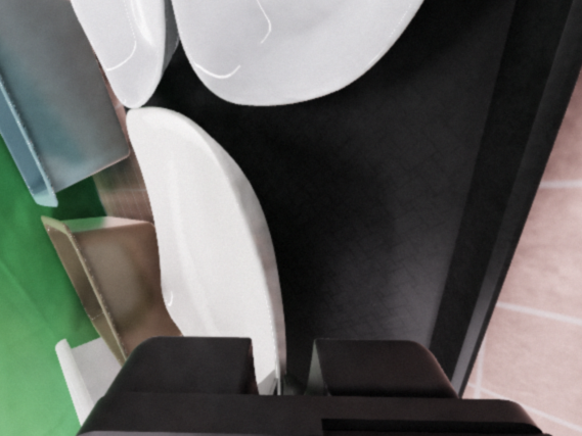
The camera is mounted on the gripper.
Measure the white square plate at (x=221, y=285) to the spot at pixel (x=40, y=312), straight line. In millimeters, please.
Best guess: 507 mm.
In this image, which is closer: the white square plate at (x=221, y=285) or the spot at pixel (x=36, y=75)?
The white square plate at (x=221, y=285) is nearer the lens.
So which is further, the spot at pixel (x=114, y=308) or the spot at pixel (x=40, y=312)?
My answer is the spot at pixel (x=40, y=312).
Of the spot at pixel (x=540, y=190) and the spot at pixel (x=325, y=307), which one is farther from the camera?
The more distant is the spot at pixel (x=325, y=307).
